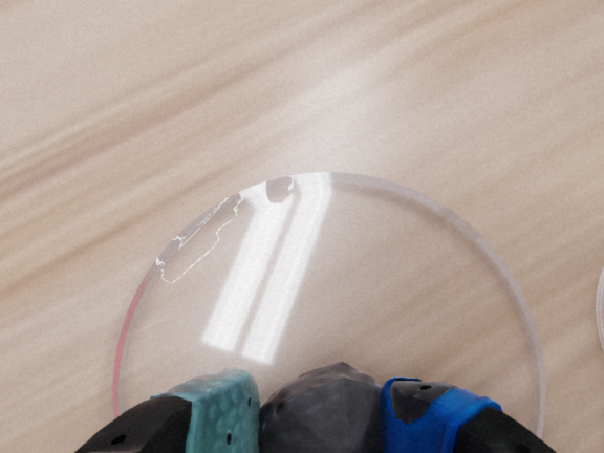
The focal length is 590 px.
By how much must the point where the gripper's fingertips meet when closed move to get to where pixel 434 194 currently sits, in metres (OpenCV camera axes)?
(0.030, -0.043, 0.031)

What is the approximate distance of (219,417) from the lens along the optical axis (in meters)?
0.10

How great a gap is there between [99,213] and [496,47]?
0.387 ft

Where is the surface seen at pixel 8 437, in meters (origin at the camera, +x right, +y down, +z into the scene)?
(-0.062, 0.045, 0.129)

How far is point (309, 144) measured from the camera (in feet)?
0.52

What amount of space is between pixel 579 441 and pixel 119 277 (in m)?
0.11

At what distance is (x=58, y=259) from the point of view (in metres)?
0.15

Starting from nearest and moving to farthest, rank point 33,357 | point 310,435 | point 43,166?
point 310,435 < point 33,357 < point 43,166

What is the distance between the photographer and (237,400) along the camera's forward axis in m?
0.10

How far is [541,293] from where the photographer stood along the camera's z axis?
0.14 m

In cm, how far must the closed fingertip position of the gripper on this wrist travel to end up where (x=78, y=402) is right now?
5.4

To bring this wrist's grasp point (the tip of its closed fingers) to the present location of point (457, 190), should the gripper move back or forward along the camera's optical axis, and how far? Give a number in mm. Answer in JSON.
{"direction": "forward", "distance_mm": 31}

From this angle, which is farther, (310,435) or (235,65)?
(235,65)

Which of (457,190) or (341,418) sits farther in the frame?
(457,190)

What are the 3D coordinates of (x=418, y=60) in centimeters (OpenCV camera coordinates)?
(3.3, -4.7, 16.7)

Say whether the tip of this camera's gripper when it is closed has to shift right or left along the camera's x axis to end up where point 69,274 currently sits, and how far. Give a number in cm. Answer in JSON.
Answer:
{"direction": "left", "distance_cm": 5.9}

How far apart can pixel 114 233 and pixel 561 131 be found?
0.388 ft

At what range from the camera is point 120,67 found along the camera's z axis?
0.558 ft

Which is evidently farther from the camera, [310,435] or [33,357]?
[33,357]

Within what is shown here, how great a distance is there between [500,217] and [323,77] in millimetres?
62

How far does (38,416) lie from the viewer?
0.13 metres

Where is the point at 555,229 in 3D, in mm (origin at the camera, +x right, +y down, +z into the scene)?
(62, 1, 144)

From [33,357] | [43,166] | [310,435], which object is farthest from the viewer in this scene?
[43,166]

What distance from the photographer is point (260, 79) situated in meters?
0.17

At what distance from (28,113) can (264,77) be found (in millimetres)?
65

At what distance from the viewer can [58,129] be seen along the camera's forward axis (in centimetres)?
16.2

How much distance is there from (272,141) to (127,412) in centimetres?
8.8
